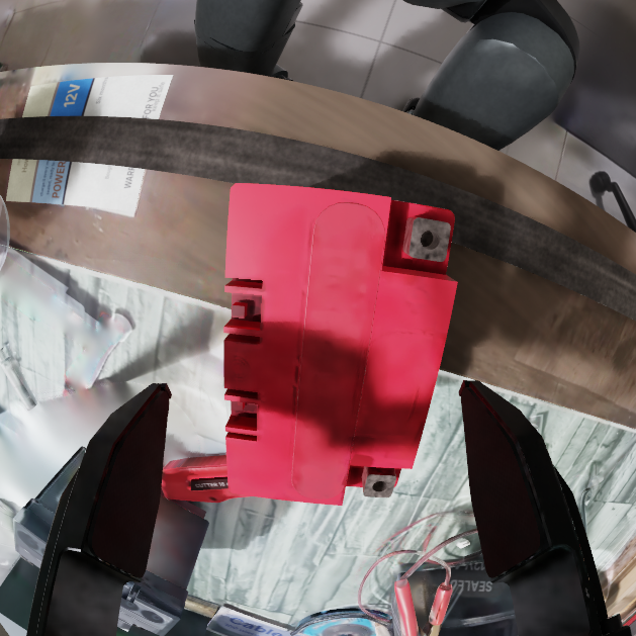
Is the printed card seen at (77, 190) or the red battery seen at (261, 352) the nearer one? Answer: The red battery.
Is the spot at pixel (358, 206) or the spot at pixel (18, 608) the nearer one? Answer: The spot at pixel (358, 206).
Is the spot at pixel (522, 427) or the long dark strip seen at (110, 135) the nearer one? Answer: The spot at pixel (522, 427).
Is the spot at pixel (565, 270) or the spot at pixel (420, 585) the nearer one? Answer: The spot at pixel (565, 270).
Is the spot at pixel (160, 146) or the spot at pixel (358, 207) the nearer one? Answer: The spot at pixel (358, 207).
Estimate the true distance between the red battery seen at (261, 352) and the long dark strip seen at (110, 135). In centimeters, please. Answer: Around 16.6 centimeters.
